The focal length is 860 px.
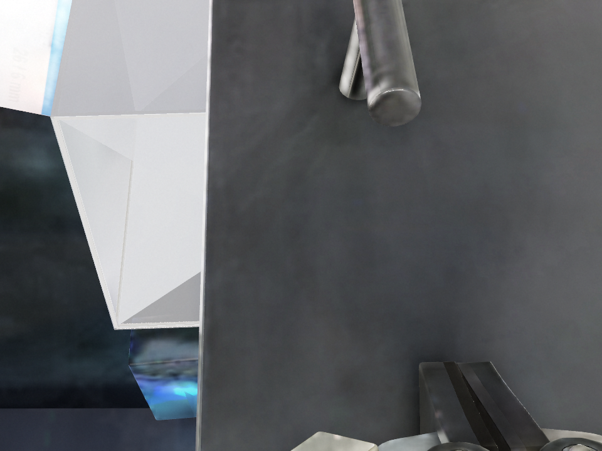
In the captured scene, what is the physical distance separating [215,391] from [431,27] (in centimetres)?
13.8

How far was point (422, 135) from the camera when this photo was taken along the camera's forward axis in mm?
228

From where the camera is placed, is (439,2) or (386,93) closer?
(386,93)

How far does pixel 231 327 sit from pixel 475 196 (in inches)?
2.91

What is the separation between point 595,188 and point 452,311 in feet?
0.197

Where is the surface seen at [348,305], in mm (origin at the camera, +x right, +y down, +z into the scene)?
(10, 18, 191)

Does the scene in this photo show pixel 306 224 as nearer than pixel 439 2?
Yes

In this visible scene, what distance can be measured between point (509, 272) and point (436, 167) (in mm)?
35

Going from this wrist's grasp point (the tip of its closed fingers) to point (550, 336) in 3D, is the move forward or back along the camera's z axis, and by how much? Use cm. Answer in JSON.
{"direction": "forward", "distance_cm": 2.5}

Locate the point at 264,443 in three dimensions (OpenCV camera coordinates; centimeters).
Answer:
(-0.7, 4.3, 16.8)

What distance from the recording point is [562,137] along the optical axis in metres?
0.236

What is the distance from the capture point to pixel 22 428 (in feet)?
2.646

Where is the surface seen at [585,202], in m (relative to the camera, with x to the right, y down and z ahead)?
(0.073, -0.006, 0.221)

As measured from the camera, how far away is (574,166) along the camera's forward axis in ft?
0.752

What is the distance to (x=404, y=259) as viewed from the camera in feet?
0.661

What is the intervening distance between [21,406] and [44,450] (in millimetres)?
50

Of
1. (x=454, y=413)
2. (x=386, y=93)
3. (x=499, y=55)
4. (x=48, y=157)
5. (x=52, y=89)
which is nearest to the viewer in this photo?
(x=454, y=413)

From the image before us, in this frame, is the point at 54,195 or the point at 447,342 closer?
the point at 447,342

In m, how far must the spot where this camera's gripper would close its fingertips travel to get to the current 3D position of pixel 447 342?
0.022

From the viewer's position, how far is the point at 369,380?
0.180 m

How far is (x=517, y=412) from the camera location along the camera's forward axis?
143 mm

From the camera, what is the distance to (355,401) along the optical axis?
176mm

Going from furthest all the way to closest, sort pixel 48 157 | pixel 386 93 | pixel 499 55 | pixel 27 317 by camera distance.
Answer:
pixel 27 317, pixel 48 157, pixel 499 55, pixel 386 93

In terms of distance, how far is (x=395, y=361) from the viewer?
0.603 ft

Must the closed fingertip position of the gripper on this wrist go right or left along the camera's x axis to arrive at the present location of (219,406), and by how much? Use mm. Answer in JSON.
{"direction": "left", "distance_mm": 46}

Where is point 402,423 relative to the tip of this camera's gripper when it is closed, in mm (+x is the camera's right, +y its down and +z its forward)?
(-9, 4, 6)
